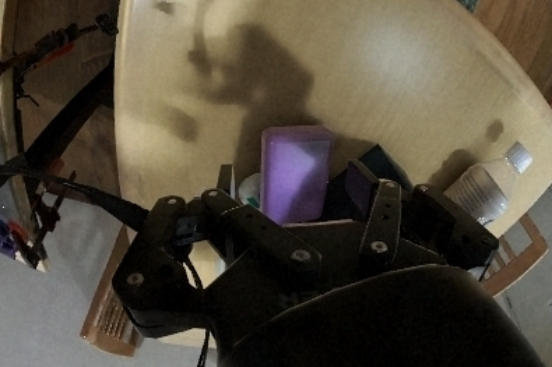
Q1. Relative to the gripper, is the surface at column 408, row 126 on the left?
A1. No.

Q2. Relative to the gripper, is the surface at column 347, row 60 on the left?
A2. No.

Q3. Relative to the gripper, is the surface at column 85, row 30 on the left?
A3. Yes.

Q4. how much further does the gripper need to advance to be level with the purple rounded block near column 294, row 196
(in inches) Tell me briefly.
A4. Close to 0.2 inches.

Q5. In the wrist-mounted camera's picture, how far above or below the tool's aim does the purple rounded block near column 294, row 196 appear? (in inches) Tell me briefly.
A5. I'd say 0.9 inches down.

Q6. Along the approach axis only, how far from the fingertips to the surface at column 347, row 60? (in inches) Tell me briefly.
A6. Something like 0.2 inches.

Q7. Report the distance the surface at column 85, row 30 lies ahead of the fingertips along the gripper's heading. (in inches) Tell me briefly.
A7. About 5.3 inches along the axis.

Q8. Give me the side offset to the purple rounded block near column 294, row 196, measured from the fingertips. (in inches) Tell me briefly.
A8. Should be 0.2 inches to the right.

